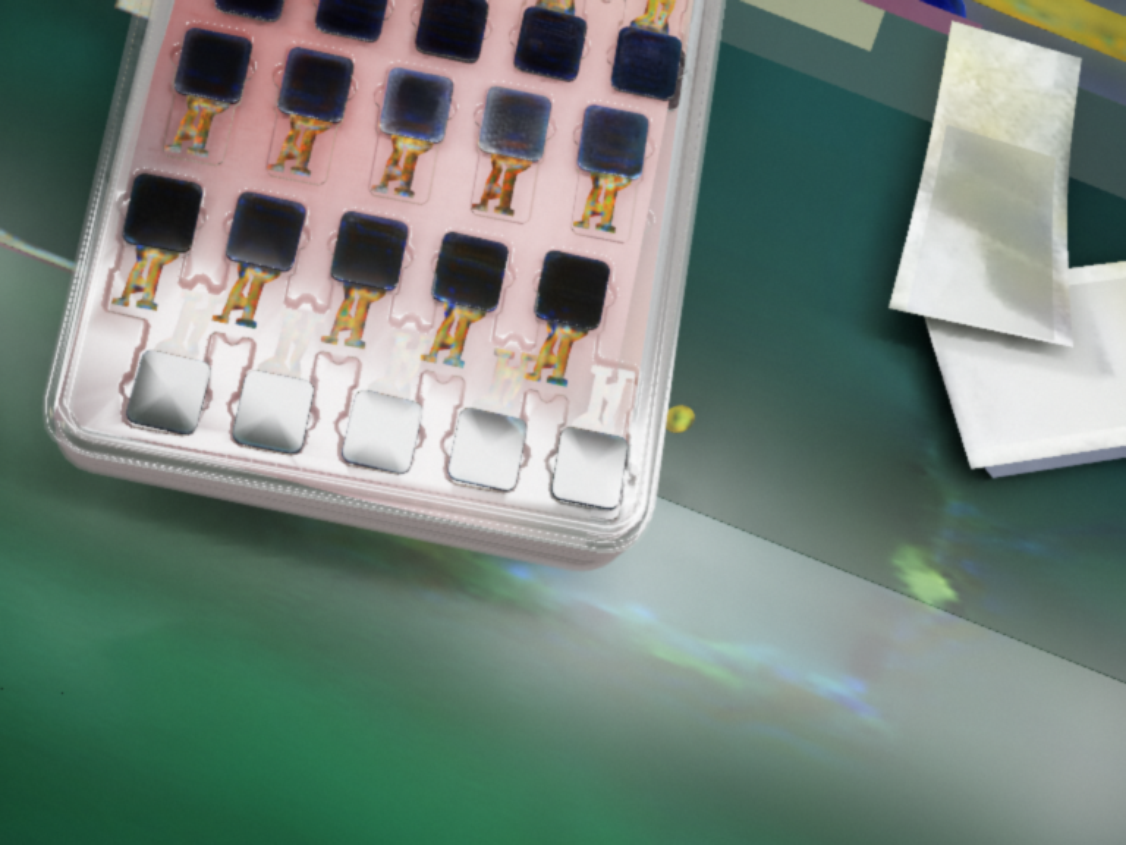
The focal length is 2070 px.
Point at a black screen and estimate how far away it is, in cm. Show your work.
Location: (156, 216)
Opposite edges: (123, 237), (189, 250)
Size in the image = √((189 − 123)² + (250 − 237)²) = 67 px
Actual size ≈ 3.3 cm
Distance = focal length × actual size ÷ size in the image = 2070 × 3.3 ÷ 67 = 102.0 cm
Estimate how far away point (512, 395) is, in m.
1.024
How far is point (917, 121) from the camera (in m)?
1.185
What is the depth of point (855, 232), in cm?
115.8
